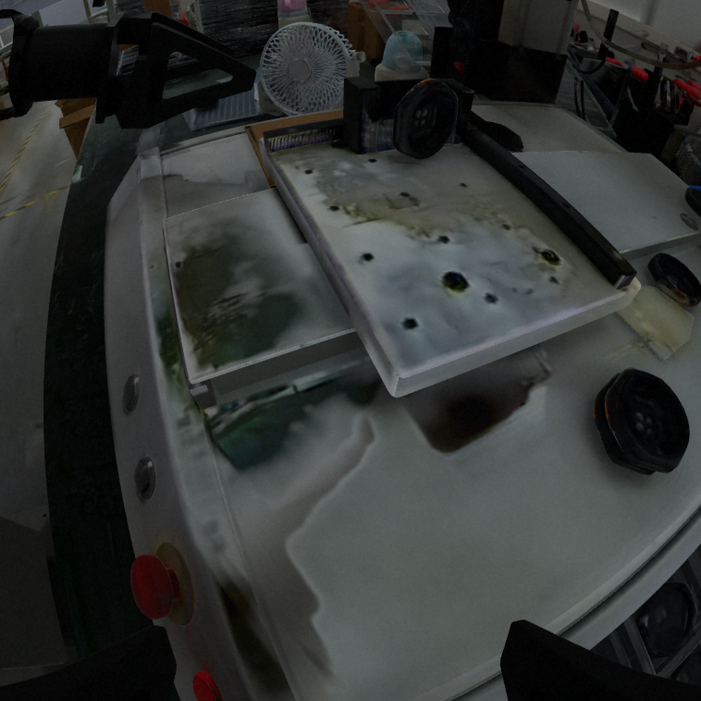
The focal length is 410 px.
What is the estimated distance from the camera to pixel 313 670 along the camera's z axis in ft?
0.378

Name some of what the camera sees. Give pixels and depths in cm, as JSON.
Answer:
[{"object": "round black housing", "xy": [640, 415], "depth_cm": 16.0}, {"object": "white desk fan", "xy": [312, 60], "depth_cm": 47.4}, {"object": "white plate", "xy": [398, 228], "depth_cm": 18.7}]

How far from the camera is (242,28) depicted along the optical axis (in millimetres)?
870

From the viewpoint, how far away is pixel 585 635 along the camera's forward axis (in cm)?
11.9

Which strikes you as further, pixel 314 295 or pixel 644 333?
pixel 644 333

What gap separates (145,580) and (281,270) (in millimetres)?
155

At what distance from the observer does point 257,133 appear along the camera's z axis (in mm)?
327

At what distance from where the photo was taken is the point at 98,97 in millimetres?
184

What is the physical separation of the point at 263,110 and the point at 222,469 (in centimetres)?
72.7

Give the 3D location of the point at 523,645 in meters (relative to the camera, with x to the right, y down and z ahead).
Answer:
(0.034, 0.056, 0.059)

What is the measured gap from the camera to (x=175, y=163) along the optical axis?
0.308 meters

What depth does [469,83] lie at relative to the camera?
0.419 meters

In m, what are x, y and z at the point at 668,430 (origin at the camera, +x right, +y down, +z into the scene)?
(0.158, 0.037, 0.157)

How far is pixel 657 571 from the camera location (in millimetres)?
132

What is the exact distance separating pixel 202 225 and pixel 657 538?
0.292 metres

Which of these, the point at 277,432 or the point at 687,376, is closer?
the point at 277,432

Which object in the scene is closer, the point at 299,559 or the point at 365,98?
the point at 299,559

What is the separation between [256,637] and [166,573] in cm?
4.7
